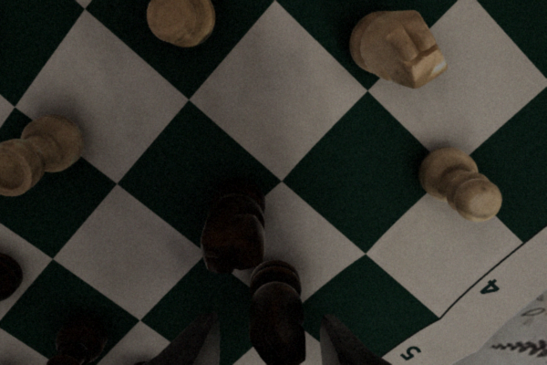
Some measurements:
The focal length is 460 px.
**Question:** Which direction, left or right, aligns the end effector with the point at (345, 5)?
**Answer:** right

**Question:** How far should the hand move laterally to line up with the point at (273, 124)?
**Answer:** 0.3 cm right

